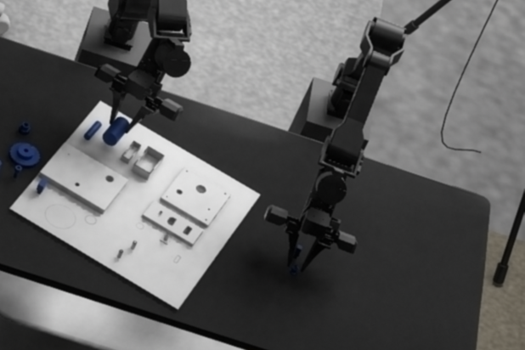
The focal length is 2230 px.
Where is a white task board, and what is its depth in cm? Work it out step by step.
Location: (133, 206)
Edge pixels: (54, 154), (218, 253)
Size in pixels = sqrt((218 - 54)^2 + (253 - 154)^2) = 192 px
Actual size ≈ 38.1 cm
Depth = focal length * actual size / size in pixels = 2230 * 38.1 / 192 = 442.5 cm
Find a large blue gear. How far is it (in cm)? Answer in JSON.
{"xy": [31, 158], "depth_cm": 443.6}
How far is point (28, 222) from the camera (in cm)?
433.6
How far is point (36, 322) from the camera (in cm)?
493.1
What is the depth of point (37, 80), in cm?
459.9
